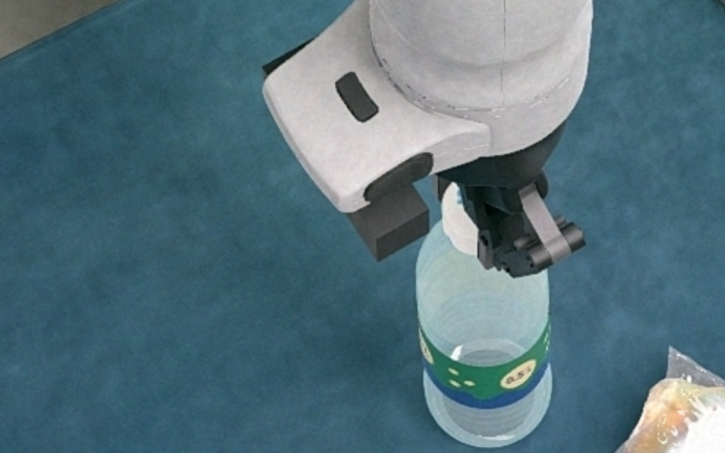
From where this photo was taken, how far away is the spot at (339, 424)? Approximately 1.63 meters.
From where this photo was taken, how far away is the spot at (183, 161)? Approximately 1.69 meters.
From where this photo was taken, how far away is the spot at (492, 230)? Approximately 1.38 meters.
